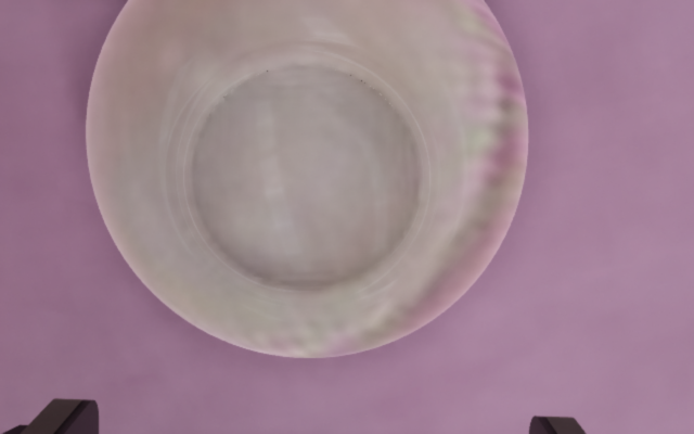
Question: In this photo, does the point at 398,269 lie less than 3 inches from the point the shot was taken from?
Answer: No.

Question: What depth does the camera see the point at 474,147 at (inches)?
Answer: 7.0

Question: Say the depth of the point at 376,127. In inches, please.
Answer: 6.8

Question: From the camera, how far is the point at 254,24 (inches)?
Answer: 6.6

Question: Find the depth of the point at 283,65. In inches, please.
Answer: 6.6

